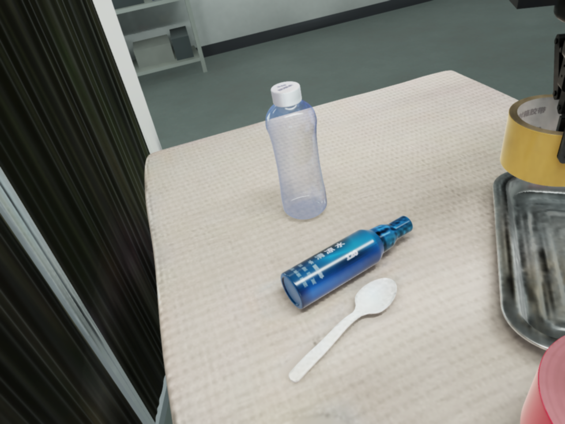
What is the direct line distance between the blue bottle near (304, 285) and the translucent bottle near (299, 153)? approximately 15.0 centimeters
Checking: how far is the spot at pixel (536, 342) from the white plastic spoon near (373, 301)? approximately 13.8 centimeters
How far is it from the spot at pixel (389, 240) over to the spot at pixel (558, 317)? approximately 16.0 centimeters
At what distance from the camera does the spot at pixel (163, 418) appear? approximately 104.8 centimeters
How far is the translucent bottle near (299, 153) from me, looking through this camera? approximately 47.4 centimeters
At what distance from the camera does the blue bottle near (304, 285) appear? approximately 40.5 centimeters
